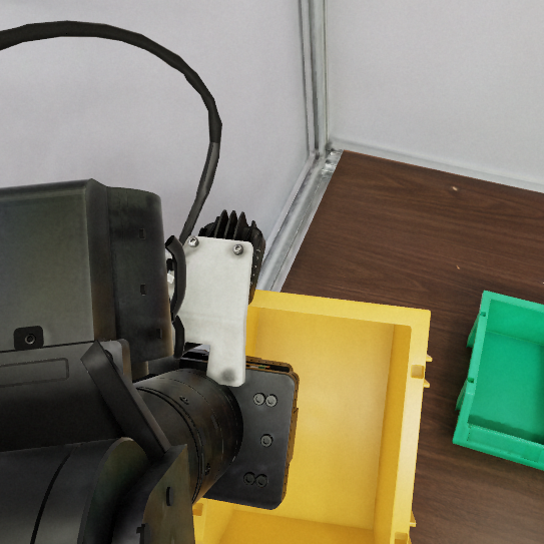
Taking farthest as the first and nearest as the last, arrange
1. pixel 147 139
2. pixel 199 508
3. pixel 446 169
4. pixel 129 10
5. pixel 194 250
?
pixel 446 169 > pixel 147 139 > pixel 129 10 > pixel 199 508 > pixel 194 250

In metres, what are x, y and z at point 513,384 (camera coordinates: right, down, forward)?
(0.303, 0.141, 0.663)

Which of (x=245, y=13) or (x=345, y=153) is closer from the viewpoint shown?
(x=245, y=13)

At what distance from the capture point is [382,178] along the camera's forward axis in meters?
0.885

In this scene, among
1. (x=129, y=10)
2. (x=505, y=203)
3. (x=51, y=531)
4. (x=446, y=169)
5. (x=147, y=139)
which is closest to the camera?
(x=51, y=531)

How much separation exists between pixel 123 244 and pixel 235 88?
511 millimetres

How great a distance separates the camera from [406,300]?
0.750 metres

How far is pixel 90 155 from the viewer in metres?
0.435

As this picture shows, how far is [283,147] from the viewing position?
86.2cm

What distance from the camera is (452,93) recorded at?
31.79 inches

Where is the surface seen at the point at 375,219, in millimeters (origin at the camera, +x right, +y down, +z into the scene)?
(162, -82, 837)

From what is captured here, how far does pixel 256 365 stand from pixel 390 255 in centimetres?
55.3

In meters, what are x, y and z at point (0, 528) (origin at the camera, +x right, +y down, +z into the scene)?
(-0.048, 0.045, 0.102)

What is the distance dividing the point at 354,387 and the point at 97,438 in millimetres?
245

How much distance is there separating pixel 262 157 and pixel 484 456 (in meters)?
0.493

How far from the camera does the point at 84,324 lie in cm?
15.6

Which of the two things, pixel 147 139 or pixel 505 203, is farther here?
pixel 505 203

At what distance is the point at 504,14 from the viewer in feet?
2.240

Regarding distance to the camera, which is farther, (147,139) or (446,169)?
(446,169)

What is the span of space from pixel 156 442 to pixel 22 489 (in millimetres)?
40

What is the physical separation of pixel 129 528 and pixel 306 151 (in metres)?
0.924

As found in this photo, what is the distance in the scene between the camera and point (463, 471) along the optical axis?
2.022 feet

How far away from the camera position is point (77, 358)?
0.155 metres
